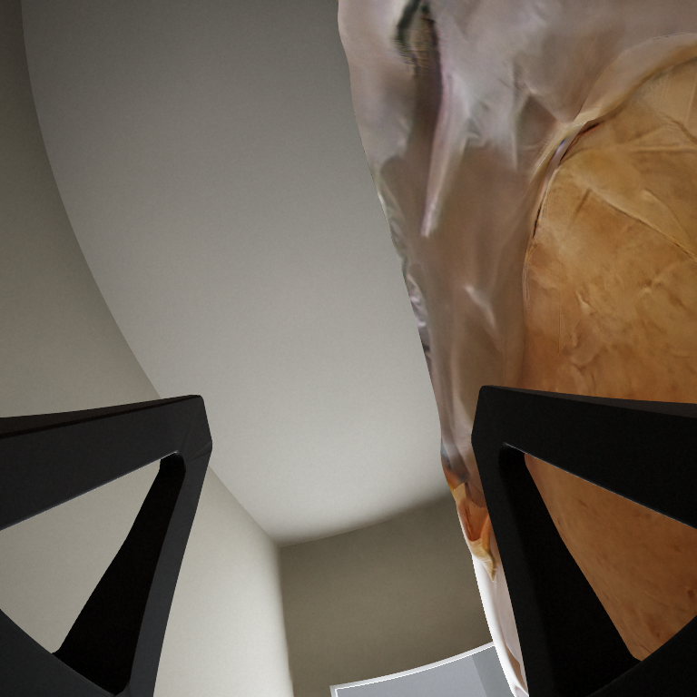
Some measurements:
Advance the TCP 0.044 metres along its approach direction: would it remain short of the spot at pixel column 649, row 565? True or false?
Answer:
False.
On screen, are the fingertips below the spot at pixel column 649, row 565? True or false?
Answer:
False.
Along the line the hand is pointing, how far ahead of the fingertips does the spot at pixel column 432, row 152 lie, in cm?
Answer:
Close to 21.0 centimetres.
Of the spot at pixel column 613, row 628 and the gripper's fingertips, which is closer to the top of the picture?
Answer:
The gripper's fingertips are closer to the top edge than the spot at pixel column 613, row 628.
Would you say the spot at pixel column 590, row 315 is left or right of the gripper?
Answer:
Right!
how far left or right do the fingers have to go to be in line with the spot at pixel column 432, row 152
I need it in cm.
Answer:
Something like 6.9 centimetres to the right.
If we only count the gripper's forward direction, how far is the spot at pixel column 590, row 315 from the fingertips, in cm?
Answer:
15.4 centimetres from the fingertips.
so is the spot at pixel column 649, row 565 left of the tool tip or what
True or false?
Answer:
False.
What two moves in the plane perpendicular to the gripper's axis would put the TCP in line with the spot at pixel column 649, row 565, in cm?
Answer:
Move 25.8 centimetres to the right and 19.1 centimetres down.
